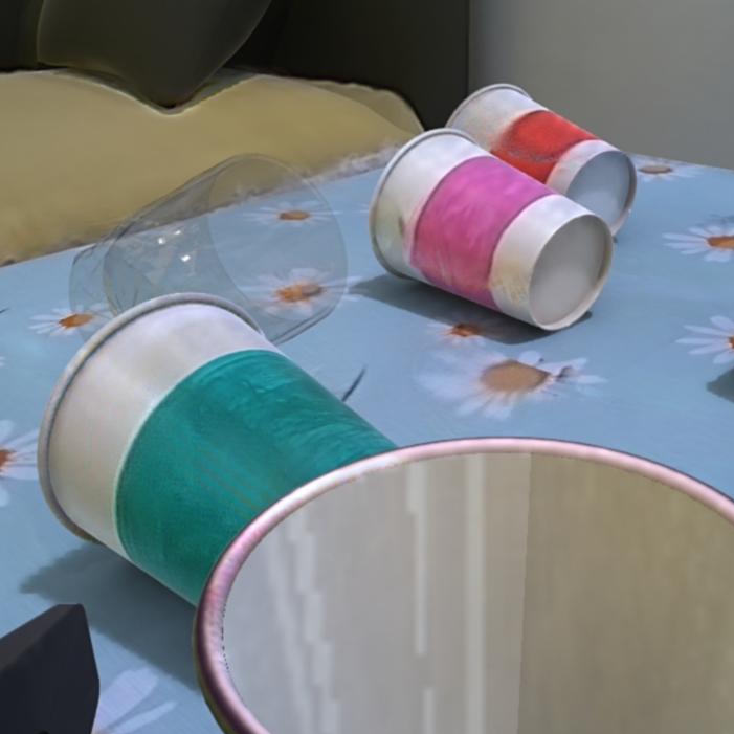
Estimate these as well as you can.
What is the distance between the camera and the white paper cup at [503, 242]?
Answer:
16.0 inches.
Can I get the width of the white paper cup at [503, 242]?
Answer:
2.4 inches.
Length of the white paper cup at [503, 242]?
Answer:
4.4 inches.
